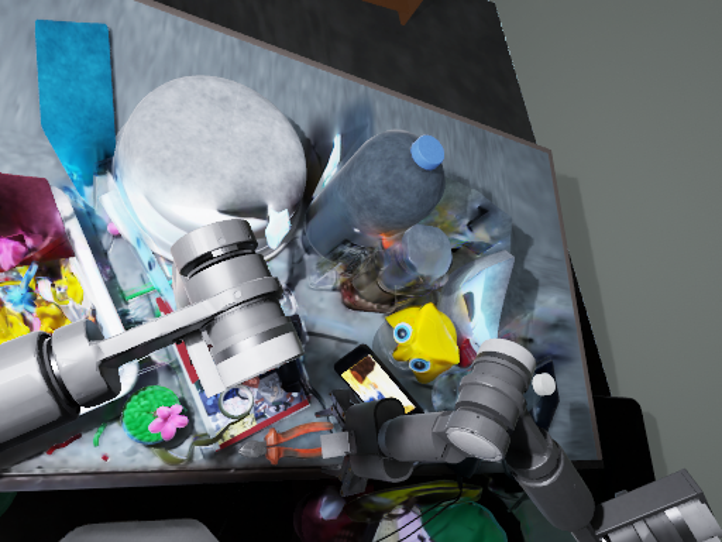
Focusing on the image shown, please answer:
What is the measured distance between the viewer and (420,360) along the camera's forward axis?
75.0 cm

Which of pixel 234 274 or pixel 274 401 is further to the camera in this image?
pixel 274 401

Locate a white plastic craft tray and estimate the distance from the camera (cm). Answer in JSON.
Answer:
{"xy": [103, 298], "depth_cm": 64.3}

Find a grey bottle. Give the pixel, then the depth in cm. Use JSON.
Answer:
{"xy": [381, 165], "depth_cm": 69.9}

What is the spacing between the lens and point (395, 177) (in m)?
0.695

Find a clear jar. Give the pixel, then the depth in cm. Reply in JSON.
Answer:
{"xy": [398, 275], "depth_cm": 74.5}

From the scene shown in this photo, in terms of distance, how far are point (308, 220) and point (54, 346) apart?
24.70 inches

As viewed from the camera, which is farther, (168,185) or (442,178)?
(442,178)

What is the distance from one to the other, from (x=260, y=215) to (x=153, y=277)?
18.6 centimetres

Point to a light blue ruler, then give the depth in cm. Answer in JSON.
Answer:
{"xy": [123, 220], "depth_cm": 73.5}

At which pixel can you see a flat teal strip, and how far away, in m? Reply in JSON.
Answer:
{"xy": [76, 117], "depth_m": 0.752}

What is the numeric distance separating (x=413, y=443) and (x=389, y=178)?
373 millimetres

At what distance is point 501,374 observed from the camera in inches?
17.58

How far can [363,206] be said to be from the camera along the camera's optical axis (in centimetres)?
73.8

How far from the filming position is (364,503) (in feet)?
3.434

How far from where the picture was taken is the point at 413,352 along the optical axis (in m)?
0.771

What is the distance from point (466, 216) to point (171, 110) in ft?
1.785

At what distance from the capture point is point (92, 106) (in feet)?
2.521

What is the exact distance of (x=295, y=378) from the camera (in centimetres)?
77.4

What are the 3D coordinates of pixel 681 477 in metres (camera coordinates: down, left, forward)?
(0.239, -0.371, 0.562)

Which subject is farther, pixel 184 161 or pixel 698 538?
pixel 184 161

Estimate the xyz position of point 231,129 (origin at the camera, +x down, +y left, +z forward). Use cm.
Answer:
(-22.2, 20.2, 75.8)
